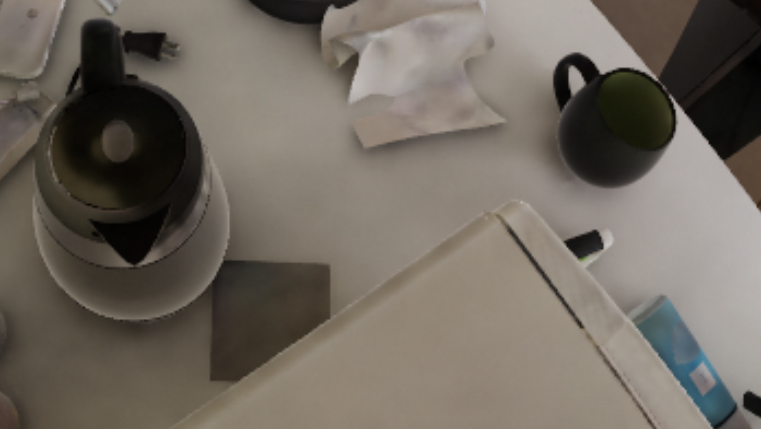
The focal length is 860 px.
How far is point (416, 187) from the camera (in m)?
0.815
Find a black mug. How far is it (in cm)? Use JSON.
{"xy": [611, 117], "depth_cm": 84.1}
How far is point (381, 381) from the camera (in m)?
0.439
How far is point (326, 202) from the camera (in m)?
0.800
